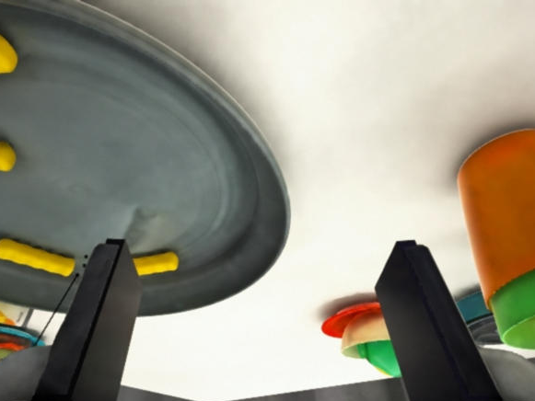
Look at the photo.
gripper tip distance to the yellow stick near (158, 263)	18.1cm
left or right from the jaws to the surface at (301, 170)	right
end effector approach offset of the surface at (61, 190)	9.9cm
the surface at (353, 200) side-to-side offset from the jaws	6.8cm to the right
